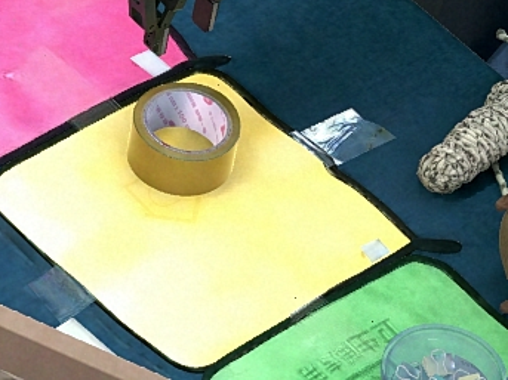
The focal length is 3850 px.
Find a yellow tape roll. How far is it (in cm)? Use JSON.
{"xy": [191, 169], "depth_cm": 352.9}
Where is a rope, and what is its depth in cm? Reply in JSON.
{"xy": [470, 144], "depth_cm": 358.8}
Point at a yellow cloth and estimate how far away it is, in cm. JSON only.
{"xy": [274, 260], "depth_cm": 351.4}
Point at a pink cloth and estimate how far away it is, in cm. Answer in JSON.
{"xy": [8, 53], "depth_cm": 366.0}
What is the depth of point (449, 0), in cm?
393.0
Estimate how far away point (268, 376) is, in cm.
341.6
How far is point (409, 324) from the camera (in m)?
3.478
